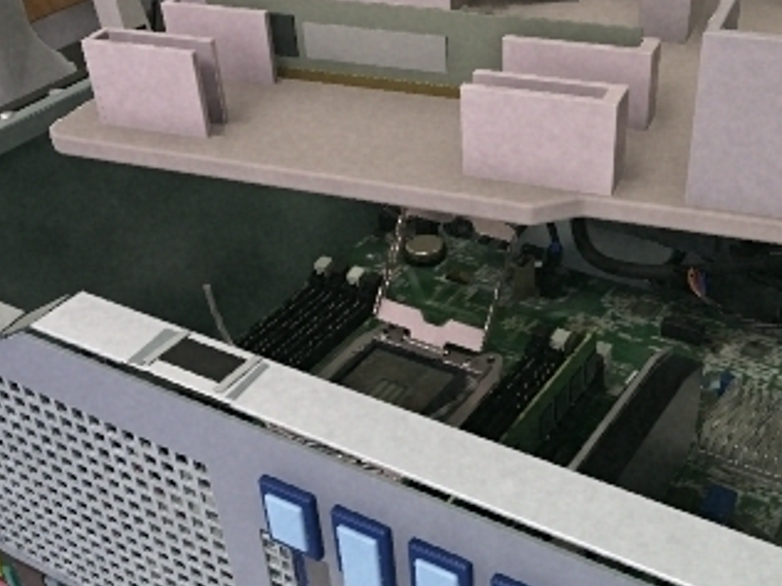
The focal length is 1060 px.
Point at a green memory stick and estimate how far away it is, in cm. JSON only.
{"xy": [322, 33], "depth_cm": 31.1}
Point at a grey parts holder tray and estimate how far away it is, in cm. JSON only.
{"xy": [699, 119], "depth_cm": 24.2}
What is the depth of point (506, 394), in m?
0.468
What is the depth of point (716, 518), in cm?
40.4
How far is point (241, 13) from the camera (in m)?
0.312
